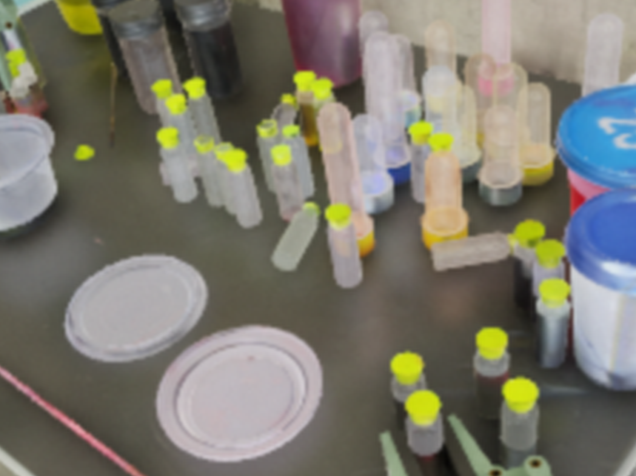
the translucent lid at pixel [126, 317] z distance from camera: 0.591 m
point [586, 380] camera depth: 0.497 m
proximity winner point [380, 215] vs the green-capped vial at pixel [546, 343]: The green-capped vial at pixel [546, 343]
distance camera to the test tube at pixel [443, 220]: 0.579 m
